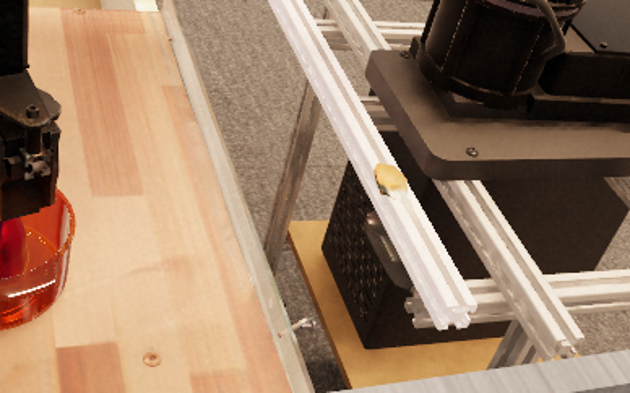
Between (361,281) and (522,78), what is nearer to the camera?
(522,78)

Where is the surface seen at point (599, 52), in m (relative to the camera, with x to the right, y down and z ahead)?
(0.192, -0.097, 0.601)

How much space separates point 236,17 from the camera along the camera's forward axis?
70.50 inches

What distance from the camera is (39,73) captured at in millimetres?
578

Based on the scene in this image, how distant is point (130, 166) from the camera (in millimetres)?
526

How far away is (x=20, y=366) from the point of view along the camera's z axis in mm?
400

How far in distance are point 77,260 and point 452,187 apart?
0.842ft

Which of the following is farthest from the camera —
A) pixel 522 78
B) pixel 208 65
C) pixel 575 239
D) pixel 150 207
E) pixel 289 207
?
pixel 208 65

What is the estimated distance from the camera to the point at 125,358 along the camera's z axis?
41.7 cm

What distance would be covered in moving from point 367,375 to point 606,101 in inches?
16.06

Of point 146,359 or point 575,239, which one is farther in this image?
point 575,239

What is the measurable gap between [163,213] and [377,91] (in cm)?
21.6

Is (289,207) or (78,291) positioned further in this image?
(289,207)

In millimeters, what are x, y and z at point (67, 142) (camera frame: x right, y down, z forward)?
(-150, -33, 530)

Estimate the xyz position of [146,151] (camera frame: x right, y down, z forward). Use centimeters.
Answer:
(-10.4, -2.8, 54.0)

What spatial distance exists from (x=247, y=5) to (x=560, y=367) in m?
1.643

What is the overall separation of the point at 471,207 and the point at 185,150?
0.186m

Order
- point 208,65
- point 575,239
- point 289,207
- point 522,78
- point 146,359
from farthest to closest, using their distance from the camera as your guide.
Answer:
point 208,65 → point 289,207 → point 575,239 → point 522,78 → point 146,359

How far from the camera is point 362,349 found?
938mm

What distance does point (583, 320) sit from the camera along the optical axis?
131.4cm

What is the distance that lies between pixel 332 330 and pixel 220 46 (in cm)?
87.9

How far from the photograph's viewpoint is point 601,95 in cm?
62.4

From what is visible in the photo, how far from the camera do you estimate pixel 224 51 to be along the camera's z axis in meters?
1.678
